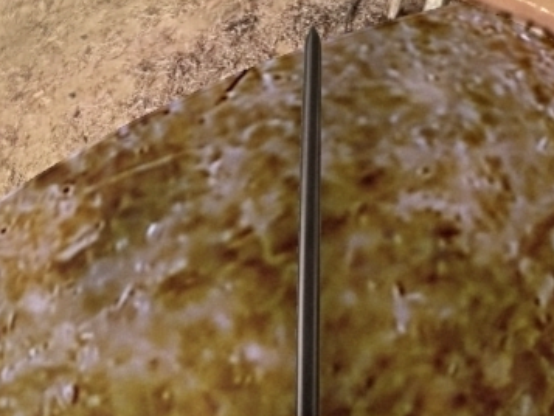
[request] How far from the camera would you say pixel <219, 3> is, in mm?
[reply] approx. 1311 millimeters
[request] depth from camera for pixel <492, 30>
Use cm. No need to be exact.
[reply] approx. 17 centimeters
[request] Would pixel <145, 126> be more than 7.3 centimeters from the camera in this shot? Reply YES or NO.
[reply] YES
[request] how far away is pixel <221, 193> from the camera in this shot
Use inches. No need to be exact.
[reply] approx. 6 inches
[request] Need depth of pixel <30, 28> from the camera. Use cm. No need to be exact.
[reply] approx. 142 centimeters
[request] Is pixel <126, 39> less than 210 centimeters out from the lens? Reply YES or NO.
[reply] YES
